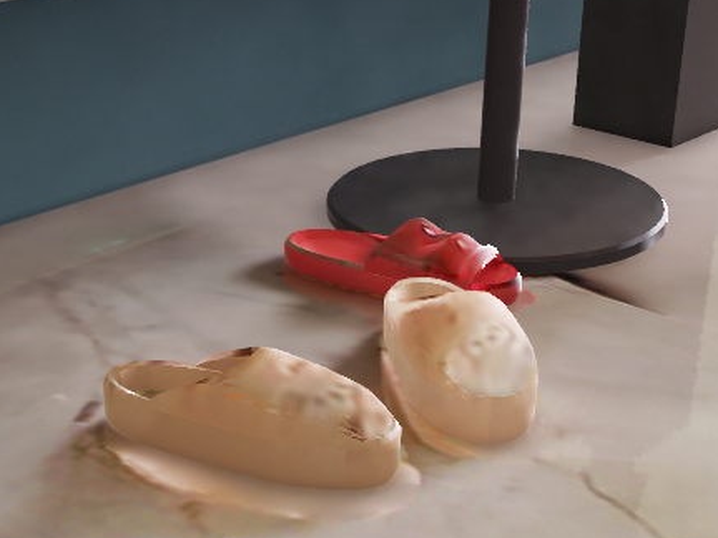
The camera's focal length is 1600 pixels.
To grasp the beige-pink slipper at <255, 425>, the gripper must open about 3.8 inches.
